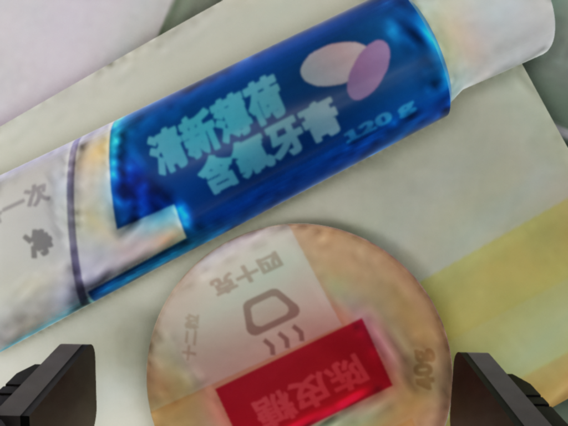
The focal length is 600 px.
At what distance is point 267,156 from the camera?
0.145m

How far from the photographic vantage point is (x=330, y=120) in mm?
142

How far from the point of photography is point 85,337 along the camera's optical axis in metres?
0.174

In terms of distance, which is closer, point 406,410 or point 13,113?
point 406,410

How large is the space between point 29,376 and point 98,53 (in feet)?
0.326

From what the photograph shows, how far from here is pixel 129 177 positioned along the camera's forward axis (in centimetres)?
15.0

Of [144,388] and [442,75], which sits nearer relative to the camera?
[442,75]

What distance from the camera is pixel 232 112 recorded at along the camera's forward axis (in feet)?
0.474

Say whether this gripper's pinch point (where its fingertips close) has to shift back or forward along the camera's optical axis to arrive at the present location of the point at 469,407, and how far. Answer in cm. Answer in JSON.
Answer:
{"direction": "back", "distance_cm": 1.9}

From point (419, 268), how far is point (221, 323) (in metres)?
0.058

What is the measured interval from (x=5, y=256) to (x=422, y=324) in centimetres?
11.1

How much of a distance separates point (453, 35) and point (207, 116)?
0.201ft

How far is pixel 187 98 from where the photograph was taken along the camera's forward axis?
0.150m

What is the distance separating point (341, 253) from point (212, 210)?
0.035m

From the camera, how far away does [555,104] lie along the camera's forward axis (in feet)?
0.577

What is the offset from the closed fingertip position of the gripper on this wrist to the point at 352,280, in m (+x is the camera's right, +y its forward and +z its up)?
(0.020, 0.007, 0.023)

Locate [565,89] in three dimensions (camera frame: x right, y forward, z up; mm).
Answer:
(82, 176, 36)

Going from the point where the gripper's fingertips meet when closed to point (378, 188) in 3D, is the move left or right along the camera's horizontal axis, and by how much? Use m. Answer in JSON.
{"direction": "right", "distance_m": 0.029}

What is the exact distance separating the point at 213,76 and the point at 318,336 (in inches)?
2.83

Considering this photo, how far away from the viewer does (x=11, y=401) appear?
0.363 ft

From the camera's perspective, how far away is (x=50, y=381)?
11.9cm

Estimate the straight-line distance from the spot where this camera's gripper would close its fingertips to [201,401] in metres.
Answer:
0.023

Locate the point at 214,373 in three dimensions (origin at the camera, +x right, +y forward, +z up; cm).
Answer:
(-1.8, 15.8, -4.2)

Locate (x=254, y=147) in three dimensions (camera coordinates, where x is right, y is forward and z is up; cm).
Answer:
(-0.7, 14.4, 1.6)
